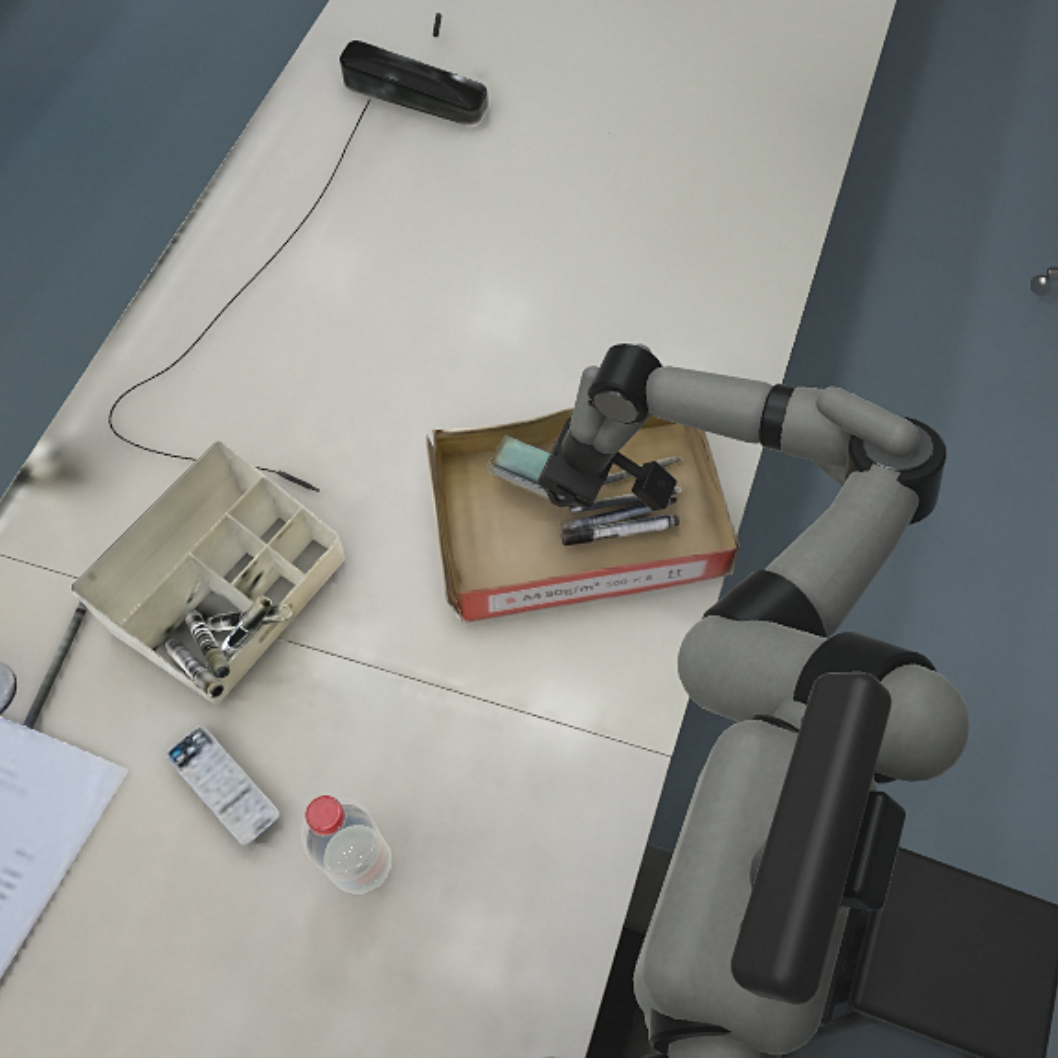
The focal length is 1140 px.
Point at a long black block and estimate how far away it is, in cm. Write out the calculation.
Position in the image: (403, 89)
Edge pixels: (340, 60), (488, 110)
Apparent size = √((488 - 340)² + (110 - 60)²) = 156 px
Actual size ≈ 22.0 cm
Distance from the camera = focal length × actual size / apparent size = 1140 × 22.0 / 156 = 160.8 cm
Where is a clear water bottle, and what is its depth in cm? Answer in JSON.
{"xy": [357, 842], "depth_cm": 103.3}
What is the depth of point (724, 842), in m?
0.725
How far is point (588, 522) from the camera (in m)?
1.382
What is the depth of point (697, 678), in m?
0.893
